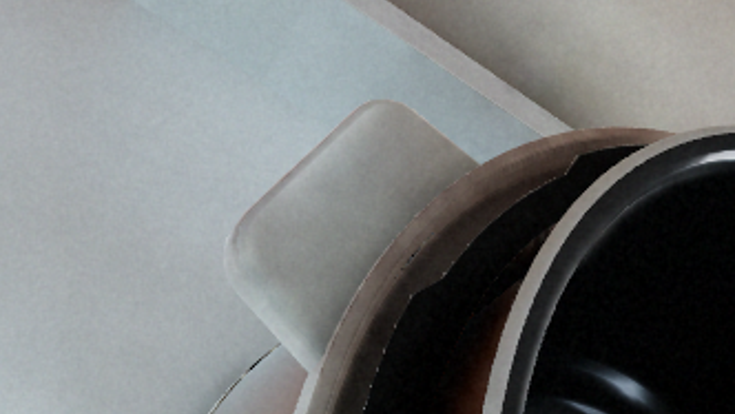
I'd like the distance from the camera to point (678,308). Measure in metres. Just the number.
0.295
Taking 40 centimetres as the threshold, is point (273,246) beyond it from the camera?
No.
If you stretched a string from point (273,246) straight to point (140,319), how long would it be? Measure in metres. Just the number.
0.209
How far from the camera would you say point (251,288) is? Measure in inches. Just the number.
7.8
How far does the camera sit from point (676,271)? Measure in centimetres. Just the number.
27.4
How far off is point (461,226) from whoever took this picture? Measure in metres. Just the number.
0.228
